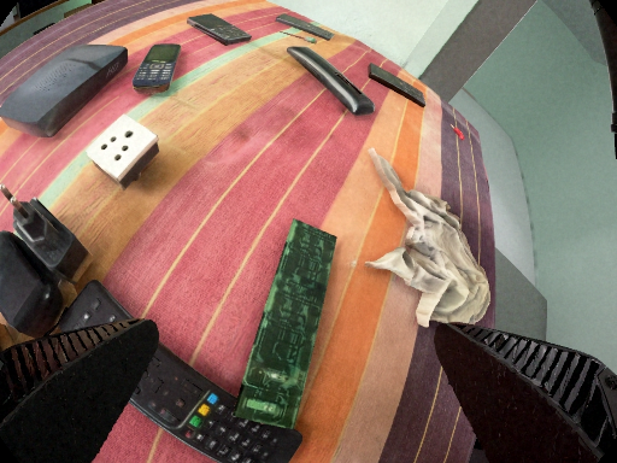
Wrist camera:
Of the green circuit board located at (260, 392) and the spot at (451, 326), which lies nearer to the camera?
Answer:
spot at (451, 326)
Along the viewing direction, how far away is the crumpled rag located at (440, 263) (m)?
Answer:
0.225
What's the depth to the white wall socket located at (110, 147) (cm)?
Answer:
14.6
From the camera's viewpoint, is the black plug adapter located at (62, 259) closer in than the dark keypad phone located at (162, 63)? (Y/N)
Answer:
Y.
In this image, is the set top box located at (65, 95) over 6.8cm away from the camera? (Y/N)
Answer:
Y.
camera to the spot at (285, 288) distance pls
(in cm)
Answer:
17.5
